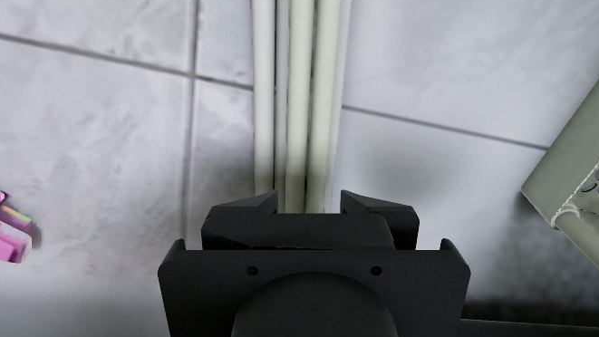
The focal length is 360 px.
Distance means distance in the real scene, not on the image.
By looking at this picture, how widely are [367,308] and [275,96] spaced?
7.39 inches

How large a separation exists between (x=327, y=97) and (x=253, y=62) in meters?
0.06

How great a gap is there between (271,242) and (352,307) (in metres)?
0.04

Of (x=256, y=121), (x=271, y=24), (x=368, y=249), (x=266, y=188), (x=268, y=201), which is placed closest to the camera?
(x=368, y=249)

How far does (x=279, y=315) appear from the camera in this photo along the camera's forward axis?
0.333 feet

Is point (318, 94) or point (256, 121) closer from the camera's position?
point (318, 94)

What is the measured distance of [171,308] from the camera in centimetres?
12.3

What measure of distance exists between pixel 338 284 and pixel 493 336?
27.5 cm

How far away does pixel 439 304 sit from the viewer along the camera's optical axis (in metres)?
0.12

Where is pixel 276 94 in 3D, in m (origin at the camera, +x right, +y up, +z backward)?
(-0.016, 0.053, -0.263)

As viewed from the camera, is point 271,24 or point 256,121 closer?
point 271,24

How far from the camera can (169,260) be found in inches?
4.56

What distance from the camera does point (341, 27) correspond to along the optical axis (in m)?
0.24

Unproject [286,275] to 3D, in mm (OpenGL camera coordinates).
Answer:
(-4, -35, -117)

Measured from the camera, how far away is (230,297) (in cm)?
12.1

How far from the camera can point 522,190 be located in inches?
12.26

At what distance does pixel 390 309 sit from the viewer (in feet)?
0.40
